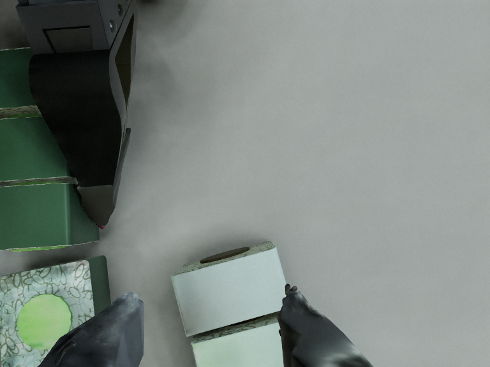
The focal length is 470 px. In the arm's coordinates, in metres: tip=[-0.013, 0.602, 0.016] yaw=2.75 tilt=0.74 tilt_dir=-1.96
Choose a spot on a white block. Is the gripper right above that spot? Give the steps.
White block: pixel (258, 292)
Where the gripper would land: (221, 273)
Error right in the image ~ 0.012 m
Error up in the image ~ -0.006 m
Image right, in the arm's axes = (cos(yaw), sin(yaw)) = (cos(2.75), sin(2.75)) = (-0.924, 0.382)
Image up, in the arm's axes = (-sin(yaw), cos(yaw)) = (-0.382, -0.924)
Move = error right * image right + error up * image up = 0.012 * (-0.924, 0.382) + (-0.006) * (-0.382, -0.924) = (-0.009, 0.010) m
New position = tip + move = (-0.013, 0.602) + (-0.009, 0.010) = (-0.022, 0.612) m
Length of the move = sqrt((-0.009)**2 + 0.010**2) = 0.013 m
Lined up (within 0.02 m)? 0.013 < 0.02, so yes
